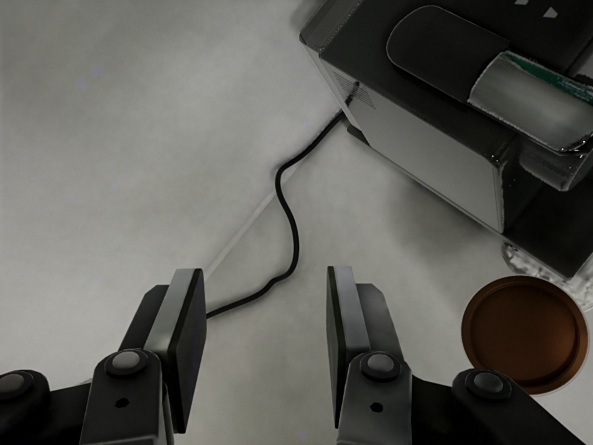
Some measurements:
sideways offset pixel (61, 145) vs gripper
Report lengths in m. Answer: left: 0.186 meters
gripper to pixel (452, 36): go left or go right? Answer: right
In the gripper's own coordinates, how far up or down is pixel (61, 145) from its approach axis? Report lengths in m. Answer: down: 0.045 meters
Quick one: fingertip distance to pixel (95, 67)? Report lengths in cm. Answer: ~35.4 centimeters
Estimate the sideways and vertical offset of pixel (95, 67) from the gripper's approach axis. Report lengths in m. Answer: left: 0.151 meters, then up: 0.017 meters
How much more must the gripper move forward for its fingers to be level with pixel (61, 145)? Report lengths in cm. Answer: ~31.6 centimeters
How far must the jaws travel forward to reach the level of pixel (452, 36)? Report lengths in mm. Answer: ~322 millimeters
